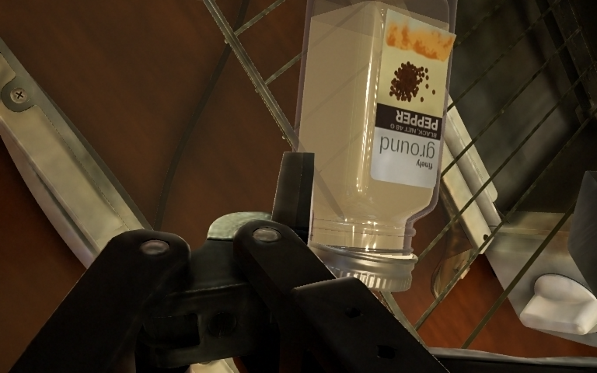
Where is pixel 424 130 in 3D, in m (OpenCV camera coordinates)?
(0.044, -0.020, 0.249)

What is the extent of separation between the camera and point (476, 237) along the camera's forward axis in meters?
0.382

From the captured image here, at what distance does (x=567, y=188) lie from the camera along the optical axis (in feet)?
1.265

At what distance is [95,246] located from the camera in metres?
0.257

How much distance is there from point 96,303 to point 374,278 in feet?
0.486

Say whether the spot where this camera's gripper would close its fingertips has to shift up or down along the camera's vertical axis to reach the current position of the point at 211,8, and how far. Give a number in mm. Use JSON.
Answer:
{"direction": "up", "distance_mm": 62}

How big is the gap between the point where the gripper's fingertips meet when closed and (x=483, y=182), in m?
0.212

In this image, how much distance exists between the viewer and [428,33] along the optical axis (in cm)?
24.7

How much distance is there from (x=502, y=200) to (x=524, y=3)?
0.377ft

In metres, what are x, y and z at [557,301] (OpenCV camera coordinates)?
(0.133, 0.059, 0.366)

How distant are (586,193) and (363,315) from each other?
0.288 ft

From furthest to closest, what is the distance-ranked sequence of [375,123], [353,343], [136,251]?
[375,123], [136,251], [353,343]

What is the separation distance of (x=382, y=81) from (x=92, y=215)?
0.112 metres

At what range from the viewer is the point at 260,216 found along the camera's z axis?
140 mm

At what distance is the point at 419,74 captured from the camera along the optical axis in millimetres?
247

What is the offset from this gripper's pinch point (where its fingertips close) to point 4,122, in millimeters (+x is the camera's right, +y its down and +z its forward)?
(-131, -22, 63)

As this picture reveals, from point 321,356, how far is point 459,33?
316 millimetres

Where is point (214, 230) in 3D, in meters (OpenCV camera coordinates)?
(-0.016, 0.008, 0.134)

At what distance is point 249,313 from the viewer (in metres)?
0.122

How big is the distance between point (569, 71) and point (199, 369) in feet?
0.894

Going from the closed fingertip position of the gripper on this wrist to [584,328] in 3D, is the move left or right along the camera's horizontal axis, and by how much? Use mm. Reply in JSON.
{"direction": "right", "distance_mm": 106}

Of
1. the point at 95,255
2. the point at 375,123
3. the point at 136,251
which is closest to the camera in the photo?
the point at 136,251

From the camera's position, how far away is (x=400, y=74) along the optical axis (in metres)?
0.242

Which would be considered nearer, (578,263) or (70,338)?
(70,338)

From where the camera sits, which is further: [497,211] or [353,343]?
[497,211]

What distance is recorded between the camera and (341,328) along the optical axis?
0.305 ft

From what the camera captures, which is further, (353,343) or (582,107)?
(582,107)
